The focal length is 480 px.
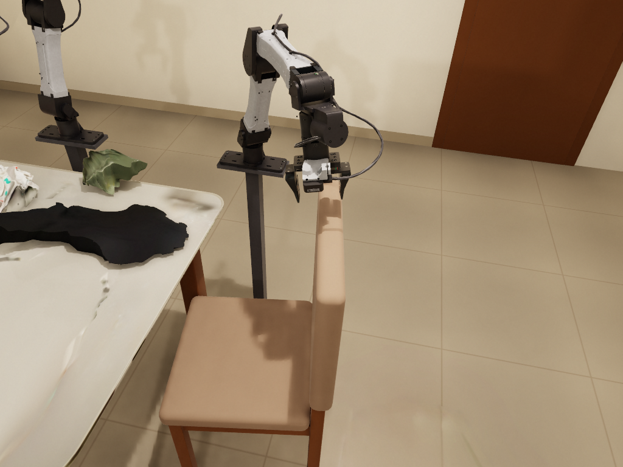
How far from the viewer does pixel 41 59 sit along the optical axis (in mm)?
1379

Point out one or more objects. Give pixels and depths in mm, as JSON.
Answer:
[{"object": "black fabric", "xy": [135, 229], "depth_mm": 1250}, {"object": "dining chair", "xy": [258, 373], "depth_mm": 1338}, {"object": "olive green cloth", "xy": [97, 173], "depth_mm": 1382}]

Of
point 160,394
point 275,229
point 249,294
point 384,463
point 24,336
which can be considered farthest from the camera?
point 275,229

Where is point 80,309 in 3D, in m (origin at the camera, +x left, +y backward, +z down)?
(0.535, -1.098, 0.176)

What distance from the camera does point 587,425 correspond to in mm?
1771

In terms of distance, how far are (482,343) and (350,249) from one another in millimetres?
781

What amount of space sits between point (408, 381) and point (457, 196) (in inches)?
53.74

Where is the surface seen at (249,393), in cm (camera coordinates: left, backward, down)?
(16.8, -129.0, 43.5)

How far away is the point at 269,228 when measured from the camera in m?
2.569

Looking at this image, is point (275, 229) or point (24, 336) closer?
point (24, 336)

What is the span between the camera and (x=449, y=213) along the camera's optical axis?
8.948ft

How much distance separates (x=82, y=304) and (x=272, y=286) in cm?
119.2

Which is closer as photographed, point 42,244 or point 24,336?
point 24,336

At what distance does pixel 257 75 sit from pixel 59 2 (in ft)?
2.141

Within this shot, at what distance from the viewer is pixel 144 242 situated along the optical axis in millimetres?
1228

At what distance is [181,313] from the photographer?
82.76 inches

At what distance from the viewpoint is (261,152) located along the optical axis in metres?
1.435

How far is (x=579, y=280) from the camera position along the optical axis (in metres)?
2.352
